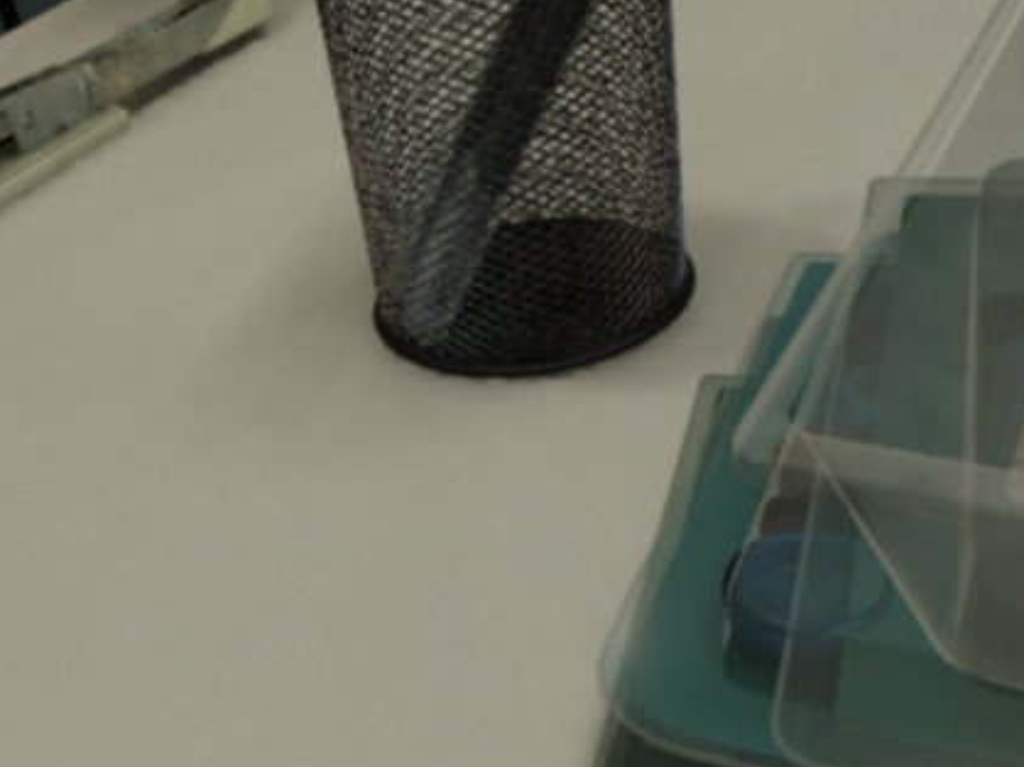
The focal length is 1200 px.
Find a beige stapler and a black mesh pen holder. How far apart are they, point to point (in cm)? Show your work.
Beige stapler: pixel (15, 128), depth ≈ 47.5 cm
Black mesh pen holder: pixel (557, 307), depth ≈ 30.6 cm
Offset across the image ≈ 20.8 cm
Depth offset = 47.5 - 30.6 = 16.9 cm
Distance = sqrt(offset across the image^2 + depth offset^2) = sqrt(20.8^2 + 16.9^2) = 26.8 cm
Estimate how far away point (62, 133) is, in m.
0.497
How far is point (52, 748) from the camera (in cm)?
21.1
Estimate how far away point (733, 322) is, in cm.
29.0
